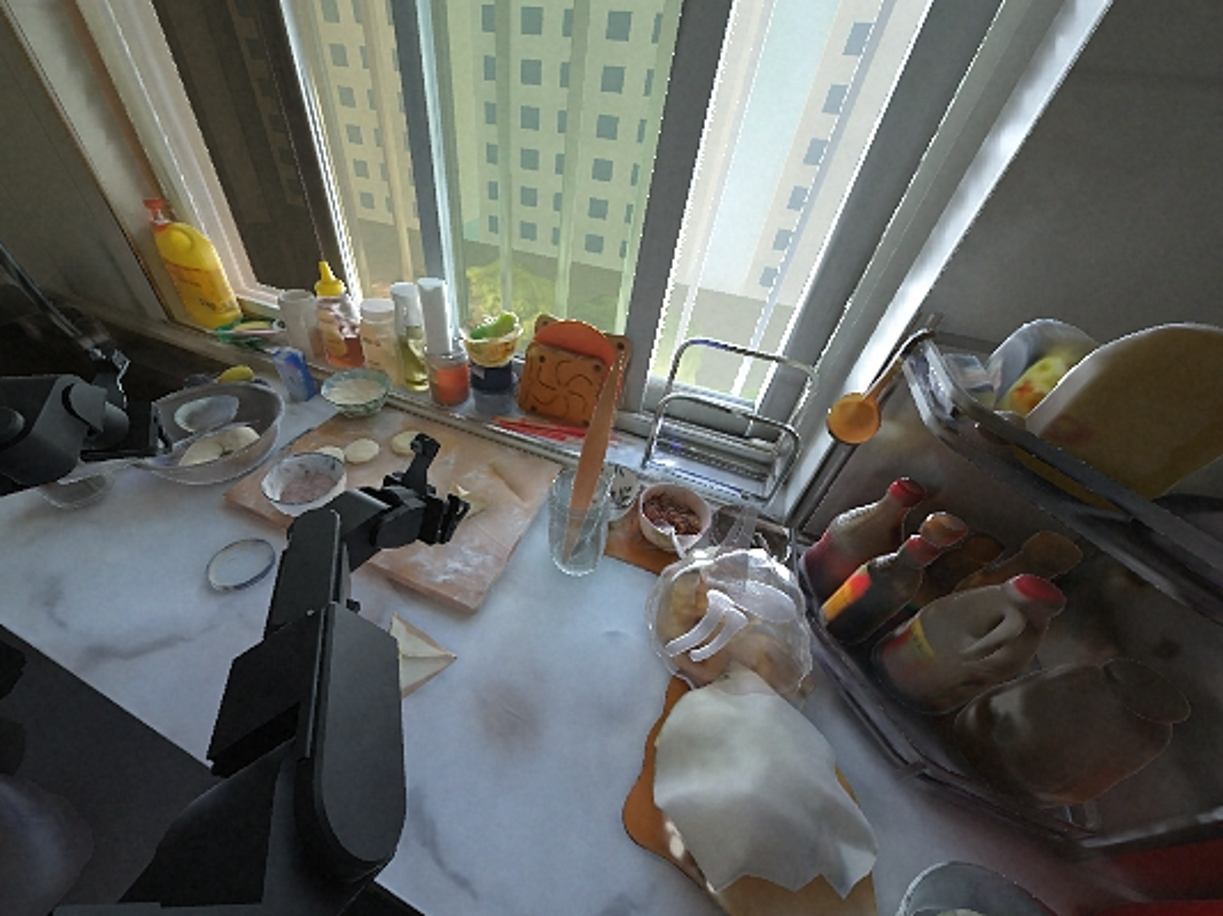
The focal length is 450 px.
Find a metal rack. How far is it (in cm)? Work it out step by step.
Location: (781, 469)
Edges: (663, 395), (800, 442)
Size in the image = sqrt((800 - 663)**2 + (442 - 395)**2) = 145 px
Actual size ~ 21.0 cm
Distance from the camera = focal length * actual size / size in the image = 450 * 21.0 / 145 = 65.2 cm
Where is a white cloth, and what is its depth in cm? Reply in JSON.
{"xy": [726, 800], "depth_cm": 39.8}
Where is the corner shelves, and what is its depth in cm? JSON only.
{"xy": [983, 453], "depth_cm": 36.8}
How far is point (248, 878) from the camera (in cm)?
21.9
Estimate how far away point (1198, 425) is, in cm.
27.7
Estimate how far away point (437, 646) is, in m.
0.576
